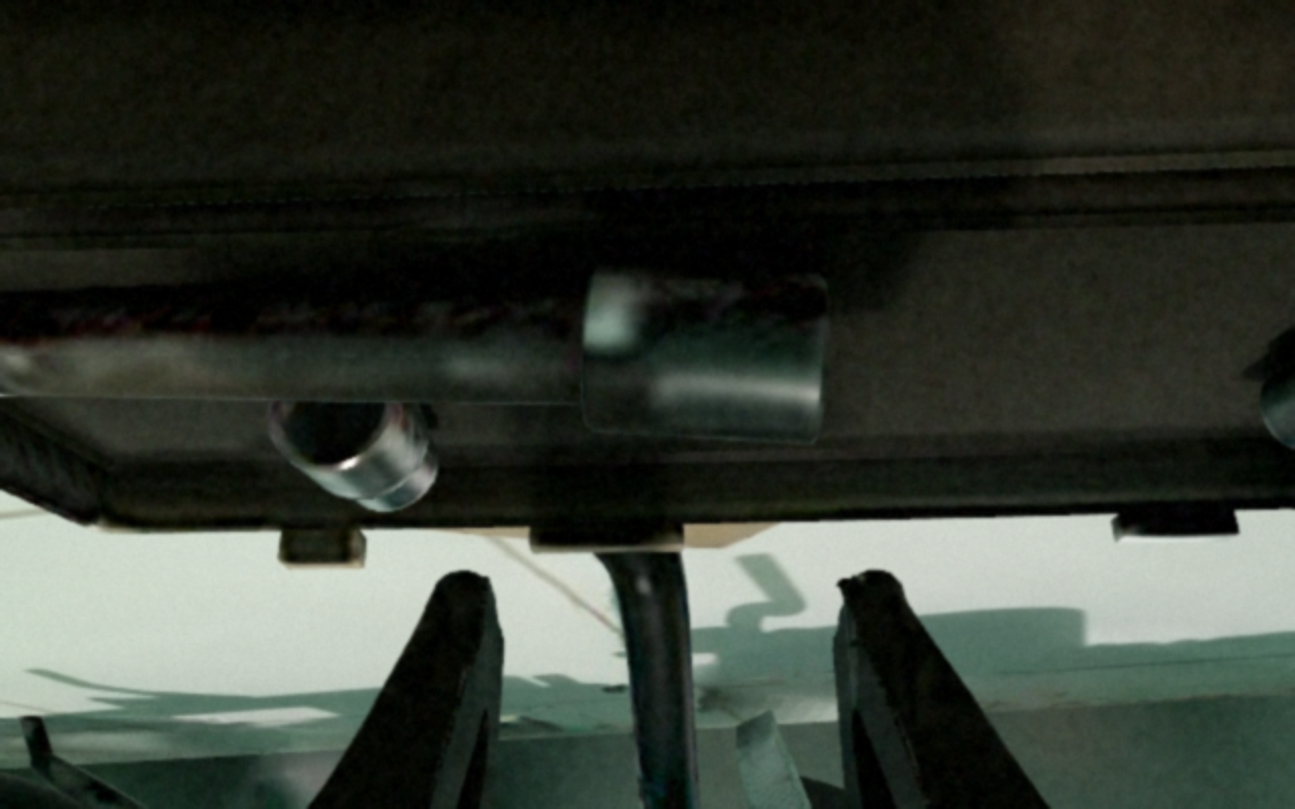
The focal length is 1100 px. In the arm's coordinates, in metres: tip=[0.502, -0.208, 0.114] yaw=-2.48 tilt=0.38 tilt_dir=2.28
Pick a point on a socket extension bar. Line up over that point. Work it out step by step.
Socket extension bar: pixel (666, 367)
Spot straight below the gripper: (656, 137)
Gap right in the picture ≈ 0.001 m
Gap up in the picture ≈ -0.030 m
Picture right, in the arm's axes = (cos(yaw), sin(yaw)) = (cos(-2.48), sin(-2.48)) = (-0.789, -0.614)
Picture up, in the arm's axes = (-sin(yaw), cos(yaw)) = (0.614, -0.789)
Move = gap right × picture right + gap up × picture up = 0.001 × (-0.789, -0.614) + (-0.030) × (0.614, -0.789) = (-0.019, 0.023) m
New position = tip + move = (0.502, -0.208) + (-0.019, 0.023) = (0.483, -0.185) m
Length of the move = √((-0.019)² + 0.023²) = 0.030 m
Already lined up (within 0.02 m)? 0.030 ≥ 0.02, so no
